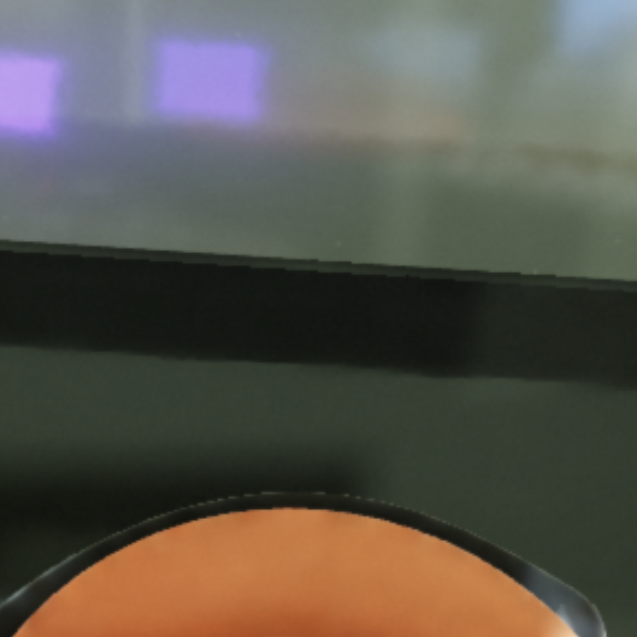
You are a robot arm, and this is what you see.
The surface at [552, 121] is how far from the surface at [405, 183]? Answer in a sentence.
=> From the surface at [405, 183] to the surface at [552, 121] it is 0.021 m.
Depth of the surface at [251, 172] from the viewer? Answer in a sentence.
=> From the lens, the surface at [251, 172] is about 0.166 m away.
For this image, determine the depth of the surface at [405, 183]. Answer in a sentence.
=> The z-distance from the camera to the surface at [405, 183] is 0.167 m.
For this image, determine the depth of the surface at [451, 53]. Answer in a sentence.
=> Relative to the camera, the surface at [451, 53] sits at a depth of 0.158 m.
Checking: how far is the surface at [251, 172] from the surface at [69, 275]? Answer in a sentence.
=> The segment joining the surface at [251, 172] and the surface at [69, 275] has a length of 0.067 m.
